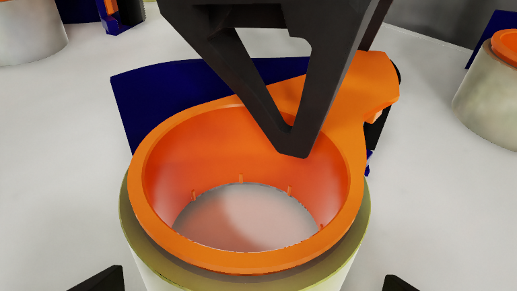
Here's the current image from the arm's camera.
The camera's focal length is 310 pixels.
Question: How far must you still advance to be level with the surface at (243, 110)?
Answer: ~5.1 cm.

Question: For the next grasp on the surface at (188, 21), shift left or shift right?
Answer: Left.

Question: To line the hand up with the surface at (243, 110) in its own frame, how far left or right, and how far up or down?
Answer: Left by 0.5 cm, up by 5.0 cm.

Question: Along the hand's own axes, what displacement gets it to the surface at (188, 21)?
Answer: Left by 2.0 cm, up by 8.5 cm, forward by 2.0 cm.

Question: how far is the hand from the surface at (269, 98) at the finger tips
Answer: ~7.0 cm.

